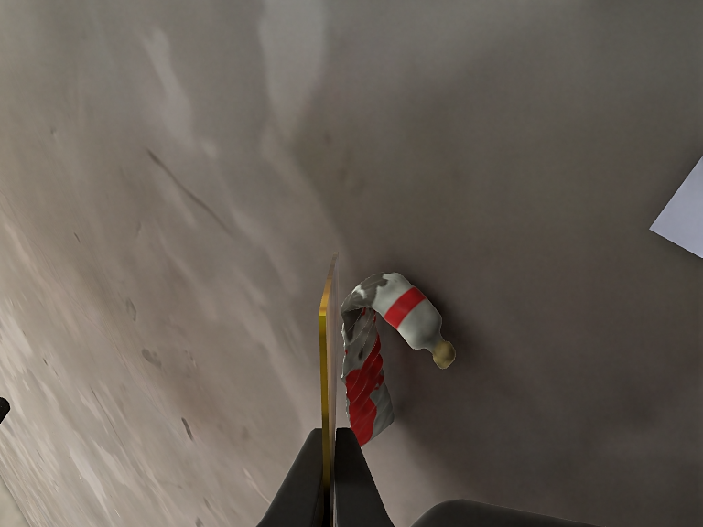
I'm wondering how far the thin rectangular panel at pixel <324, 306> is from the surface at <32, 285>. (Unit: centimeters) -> 92.9 centimeters
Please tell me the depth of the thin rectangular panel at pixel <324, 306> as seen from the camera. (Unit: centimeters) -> 10.4 centimeters
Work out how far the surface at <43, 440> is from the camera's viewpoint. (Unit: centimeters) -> 154.0 centimeters
